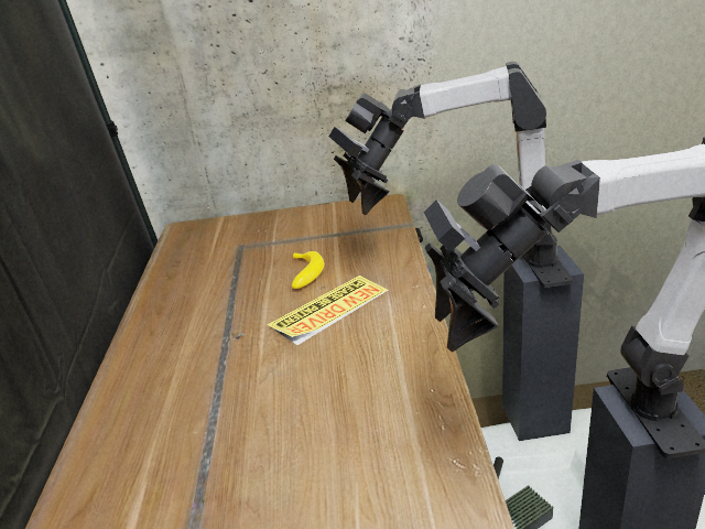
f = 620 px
Pixel (129,517) and the bumper sticker at pixel (361,285): which is further from the camera? Reply in plain English.
The bumper sticker at pixel (361,285) is farther.
Given pixel (172,433) and pixel (64,17), return the one farther from the camera. Reply in plain English.
Pixel (64,17) is more distant.
How much deeper does pixel (605,282) sit in the image than the yellow banana at pixel (314,263), in metres? Reply in plain English.
That's about 0.59 m.
Depth to pixel (2,211), please. I need it in metres. Reply in plain English.
That's 1.03 m.
Report the depth value at pixel (130,89). I need it in metres. Reply in plain English.
The depth is 1.71 m.
What depth would a depth sensor at the camera report for pixel (382,290), in metres? Reply in plain English.
1.43 m, roughly.
How far does the yellow banana at pixel (314,263) sit from the bumper sticker at pixel (361,285), in metres? Reply in plain English.
About 0.14 m, straight-line.
